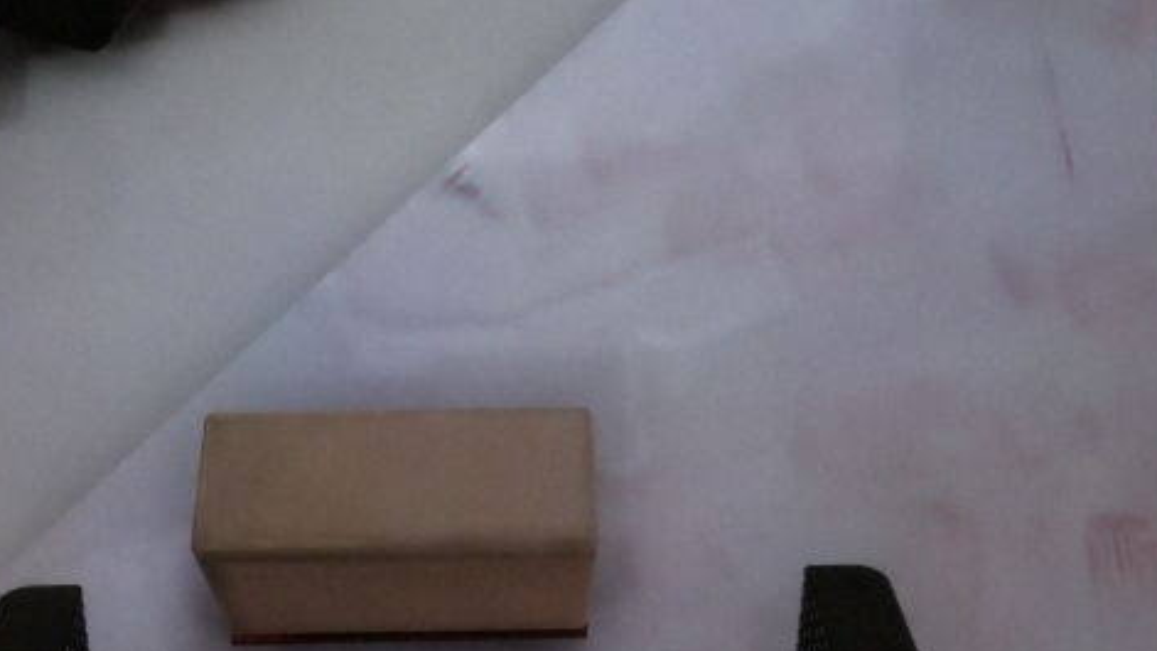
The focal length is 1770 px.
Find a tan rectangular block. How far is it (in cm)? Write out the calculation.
Pixel: (367, 566)
Edges: (191, 529), (598, 523)
Apparent size = √((598 − 191)² + (529 − 523)²) = 407 px
Real size ≈ 4.5 cm
Distance = focal length × real size / apparent size = 1770 × 4.5 / 407 = 19.6 cm
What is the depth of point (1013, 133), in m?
0.26
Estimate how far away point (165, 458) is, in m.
0.24
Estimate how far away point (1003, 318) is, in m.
0.25
